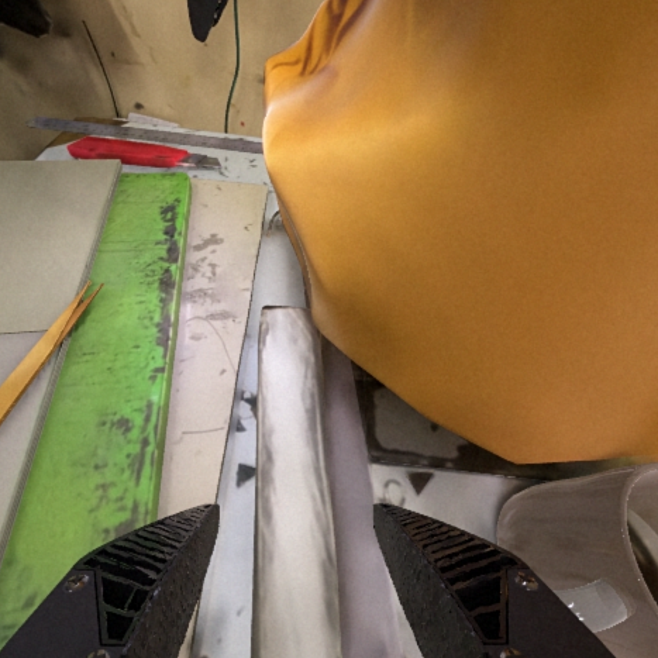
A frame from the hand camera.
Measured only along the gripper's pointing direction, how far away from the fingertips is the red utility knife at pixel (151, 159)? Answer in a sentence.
In the pointing direction, the distance still to close between the jaws and the red utility knife at pixel (151, 159) is 19.0 cm.
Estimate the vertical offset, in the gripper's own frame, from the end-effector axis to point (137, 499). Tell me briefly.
Move 1.2 cm down.
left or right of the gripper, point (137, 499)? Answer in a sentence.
To bring the tool in line with point (137, 499), nudge it left.
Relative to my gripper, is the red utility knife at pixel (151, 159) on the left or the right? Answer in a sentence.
To grasp the red utility knife at pixel (151, 159), the jaws have to slide left.
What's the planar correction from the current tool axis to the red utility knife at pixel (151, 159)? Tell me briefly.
Shift 15.9 cm left and 26.7 cm up.
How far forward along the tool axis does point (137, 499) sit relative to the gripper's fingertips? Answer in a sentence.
Depth-wise, along the approach, point (137, 499) lies in front of the fingers by 3.0 cm.
